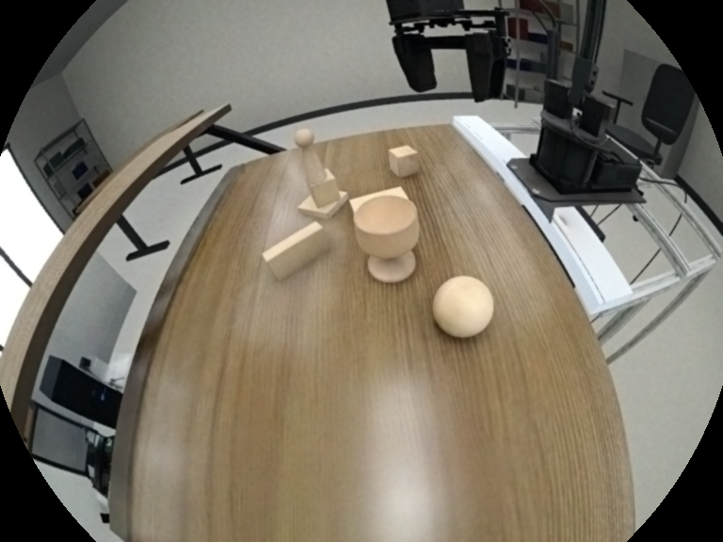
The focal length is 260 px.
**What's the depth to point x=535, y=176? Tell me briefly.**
It's 11.6 in away.

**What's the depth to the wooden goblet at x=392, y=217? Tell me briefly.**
It's 8.3 in away.

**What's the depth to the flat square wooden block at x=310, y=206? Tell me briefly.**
It's 11.6 in away.

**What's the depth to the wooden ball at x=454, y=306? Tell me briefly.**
It's 5.9 in away.

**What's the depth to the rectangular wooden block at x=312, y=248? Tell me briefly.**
It's 9.5 in away.

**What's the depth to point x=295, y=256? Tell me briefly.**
It's 9.2 in away.

